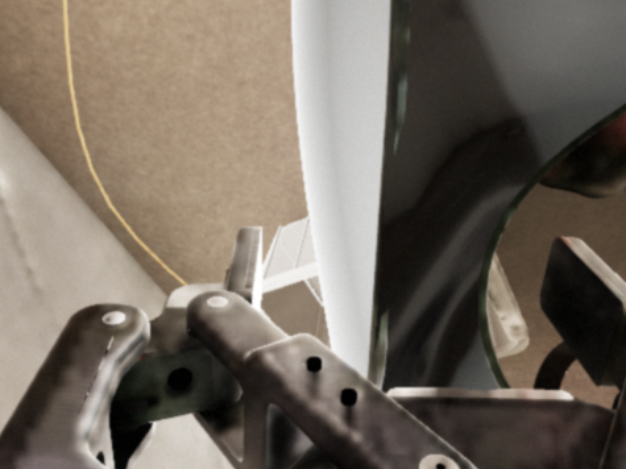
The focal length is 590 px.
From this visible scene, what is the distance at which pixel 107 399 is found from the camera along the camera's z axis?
9.1 centimetres

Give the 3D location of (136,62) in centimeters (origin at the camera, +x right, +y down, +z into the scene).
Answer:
(-22.0, -21.4, 73.8)

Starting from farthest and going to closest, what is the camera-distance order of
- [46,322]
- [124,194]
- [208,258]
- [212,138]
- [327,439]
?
[208,258]
[124,194]
[212,138]
[46,322]
[327,439]

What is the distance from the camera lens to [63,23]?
71.4 centimetres

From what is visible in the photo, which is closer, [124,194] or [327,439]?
[327,439]

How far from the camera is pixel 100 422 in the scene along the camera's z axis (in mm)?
88

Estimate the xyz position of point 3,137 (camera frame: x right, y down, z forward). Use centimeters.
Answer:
(-33.3, -10.4, 63.5)

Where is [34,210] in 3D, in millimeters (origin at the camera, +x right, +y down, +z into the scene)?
(-298, -26, 632)

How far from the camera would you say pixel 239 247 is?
0.142 m

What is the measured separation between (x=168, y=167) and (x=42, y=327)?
1.082ft

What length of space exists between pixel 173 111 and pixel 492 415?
2.435 ft

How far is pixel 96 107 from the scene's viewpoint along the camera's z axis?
78.3 cm

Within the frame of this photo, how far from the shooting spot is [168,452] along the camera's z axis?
66.8cm

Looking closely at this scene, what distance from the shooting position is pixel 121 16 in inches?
27.66

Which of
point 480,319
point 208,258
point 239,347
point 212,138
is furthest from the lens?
point 208,258

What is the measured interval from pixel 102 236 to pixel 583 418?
71.1 centimetres

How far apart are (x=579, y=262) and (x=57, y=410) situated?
0.392 ft

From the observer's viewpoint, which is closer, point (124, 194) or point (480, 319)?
point (480, 319)

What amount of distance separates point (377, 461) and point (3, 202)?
61.1cm

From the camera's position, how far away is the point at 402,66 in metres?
0.131

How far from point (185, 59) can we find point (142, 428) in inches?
26.71

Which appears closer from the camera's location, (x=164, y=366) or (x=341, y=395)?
(x=341, y=395)

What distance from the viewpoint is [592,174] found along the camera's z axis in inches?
16.83
